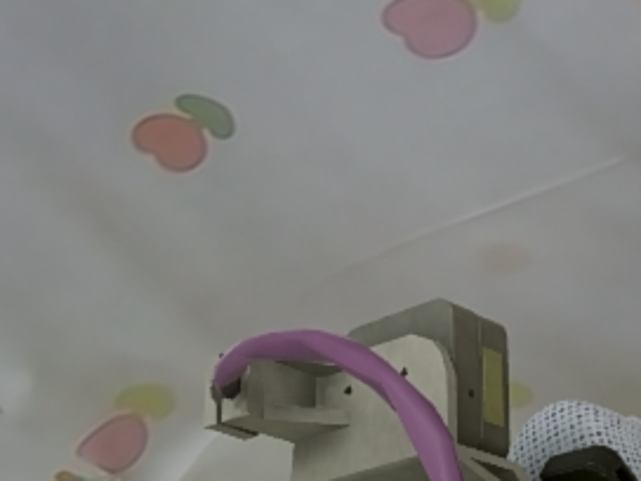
Prompt: For this image, determine the depth of point (380, 404). Tell me briefly.
Response: Roughly 37.3 centimetres.

Prompt: Report the depth value at point (248, 387). Tell me briefly.
Response: Close to 37.5 centimetres.

Prompt: Which of these is closer to the viewer: point (408, 324) or point (300, 343)? Tell me briefly.
Response: The closer one is point (300, 343).

